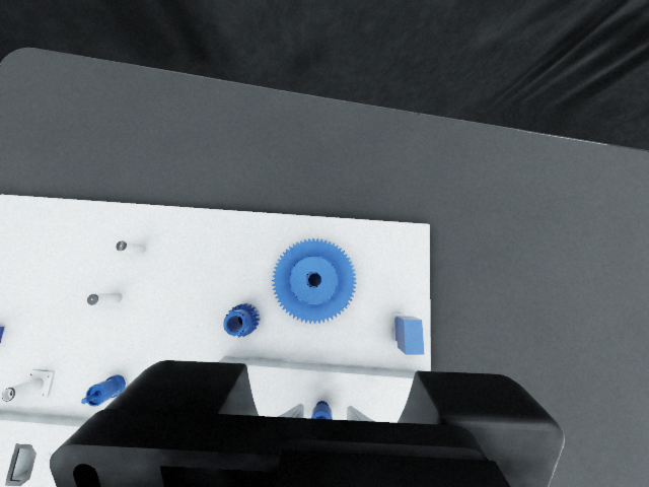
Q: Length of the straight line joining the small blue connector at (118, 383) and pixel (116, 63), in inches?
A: 11.3
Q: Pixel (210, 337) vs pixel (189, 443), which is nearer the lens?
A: pixel (189, 443)
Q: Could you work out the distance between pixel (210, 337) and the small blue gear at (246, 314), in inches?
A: 1.5
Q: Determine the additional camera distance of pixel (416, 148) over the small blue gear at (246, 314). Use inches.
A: 1.8
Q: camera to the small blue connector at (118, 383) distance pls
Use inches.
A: 6.3
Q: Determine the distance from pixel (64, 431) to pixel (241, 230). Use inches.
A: 6.9
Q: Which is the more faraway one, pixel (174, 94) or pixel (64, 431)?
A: pixel (174, 94)
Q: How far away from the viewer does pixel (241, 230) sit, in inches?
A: 7.2
